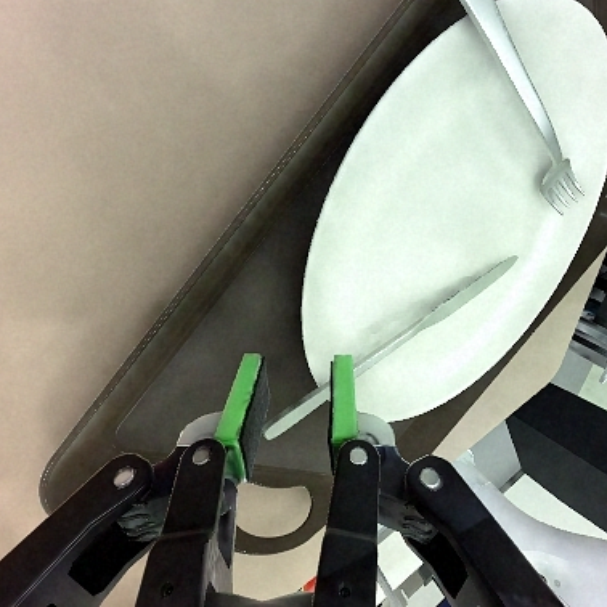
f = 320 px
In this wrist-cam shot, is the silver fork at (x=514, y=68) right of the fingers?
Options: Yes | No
Yes
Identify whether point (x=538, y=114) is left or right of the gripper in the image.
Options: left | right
right
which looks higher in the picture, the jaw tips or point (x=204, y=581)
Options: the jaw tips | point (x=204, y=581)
the jaw tips
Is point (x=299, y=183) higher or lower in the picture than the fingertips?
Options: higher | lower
higher
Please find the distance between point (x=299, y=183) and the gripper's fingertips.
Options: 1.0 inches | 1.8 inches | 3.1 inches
3.1 inches
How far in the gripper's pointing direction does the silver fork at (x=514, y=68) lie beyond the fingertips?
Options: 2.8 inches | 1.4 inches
2.8 inches
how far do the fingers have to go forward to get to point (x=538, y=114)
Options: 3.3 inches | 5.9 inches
3.3 inches
